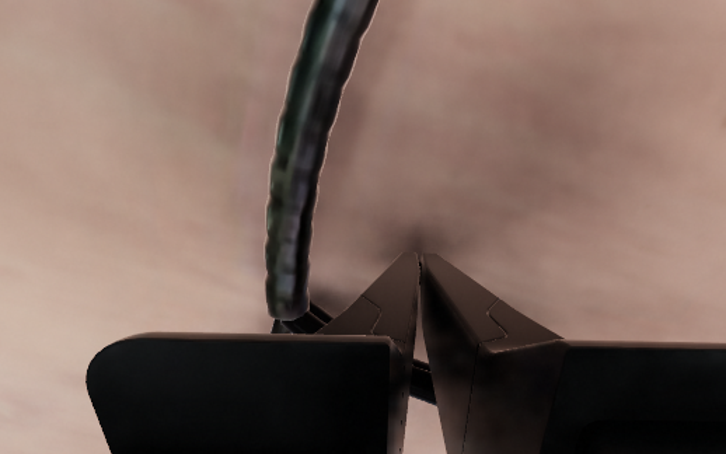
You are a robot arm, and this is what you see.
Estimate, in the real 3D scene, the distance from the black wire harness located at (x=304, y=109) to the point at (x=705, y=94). Somewhere around 9.7 cm.
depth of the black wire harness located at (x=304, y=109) About 8.4 cm from the camera.
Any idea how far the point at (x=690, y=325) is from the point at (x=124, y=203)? roughly 17.7 cm
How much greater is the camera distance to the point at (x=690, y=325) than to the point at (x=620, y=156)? 2.1 cm farther.
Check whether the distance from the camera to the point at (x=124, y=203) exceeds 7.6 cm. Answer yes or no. Yes.
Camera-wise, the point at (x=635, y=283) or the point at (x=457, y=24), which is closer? The point at (x=457, y=24) is the nearer one.
